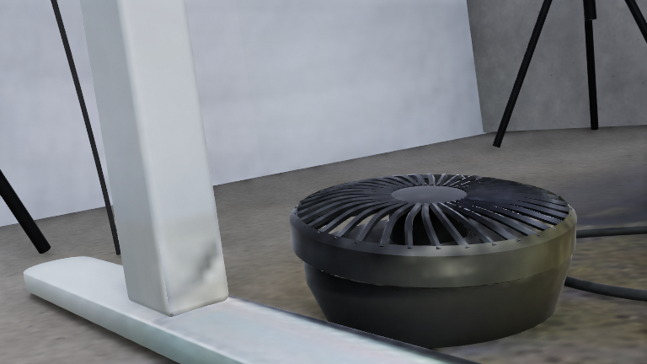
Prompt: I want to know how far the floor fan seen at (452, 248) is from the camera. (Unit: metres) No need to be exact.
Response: Depth: 0.4 m.

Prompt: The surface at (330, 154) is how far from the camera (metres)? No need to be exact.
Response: I'd estimate 1.9 m.

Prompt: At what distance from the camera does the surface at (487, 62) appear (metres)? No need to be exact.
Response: Roughly 2.1 m from the viewpoint.

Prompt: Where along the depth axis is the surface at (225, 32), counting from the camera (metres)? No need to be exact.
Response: Close to 1.7 m.

